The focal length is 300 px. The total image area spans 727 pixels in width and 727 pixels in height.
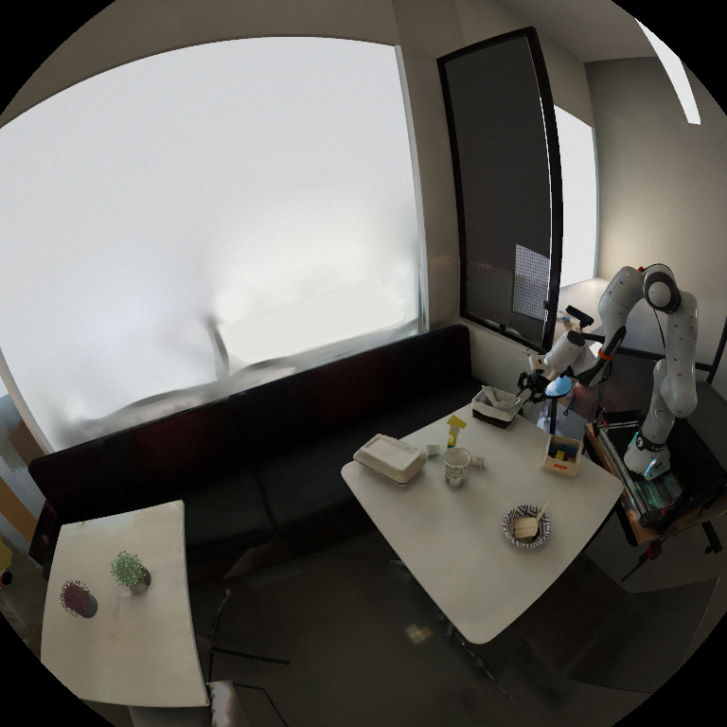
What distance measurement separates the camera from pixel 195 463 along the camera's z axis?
1333mm

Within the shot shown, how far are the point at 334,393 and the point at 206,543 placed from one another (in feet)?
3.179

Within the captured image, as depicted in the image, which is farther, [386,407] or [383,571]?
[386,407]

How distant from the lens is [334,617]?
1080mm

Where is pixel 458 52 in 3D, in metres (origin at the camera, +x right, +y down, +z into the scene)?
(0.556, -1.817, 1.032)

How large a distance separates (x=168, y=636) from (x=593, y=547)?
6.295ft

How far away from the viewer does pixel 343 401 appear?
5.223 feet

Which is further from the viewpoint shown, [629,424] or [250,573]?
[250,573]

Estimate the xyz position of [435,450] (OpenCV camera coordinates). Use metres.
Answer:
(0.258, 0.309, 1.031)

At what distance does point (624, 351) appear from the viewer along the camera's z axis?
3.397 ft

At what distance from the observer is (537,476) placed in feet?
2.856

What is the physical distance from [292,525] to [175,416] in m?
0.765

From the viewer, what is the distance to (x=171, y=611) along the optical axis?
528mm

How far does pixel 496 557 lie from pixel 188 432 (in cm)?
138.4

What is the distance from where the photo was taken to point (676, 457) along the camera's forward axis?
69.8 cm

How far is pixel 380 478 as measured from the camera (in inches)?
38.68

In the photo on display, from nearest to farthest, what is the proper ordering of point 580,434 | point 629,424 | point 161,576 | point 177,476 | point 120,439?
point 161,576 → point 629,424 → point 120,439 → point 177,476 → point 580,434
